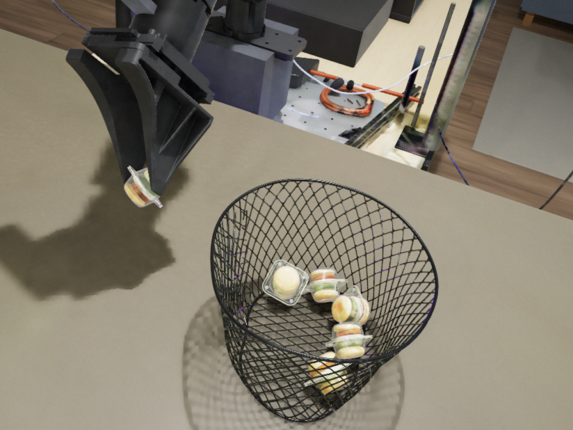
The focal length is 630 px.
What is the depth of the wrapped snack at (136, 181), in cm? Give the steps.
Actual size ≈ 3.7 cm
Edges: (130, 166), (147, 205)
Apparent size = √((147 - 130)² + (205 - 166)²) = 43 px
Distance = focal length · actual size / apparent size = 630 · 3.7 / 43 = 54.2 cm
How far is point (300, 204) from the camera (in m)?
0.702
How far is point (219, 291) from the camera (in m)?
0.488
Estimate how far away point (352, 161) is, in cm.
77.7
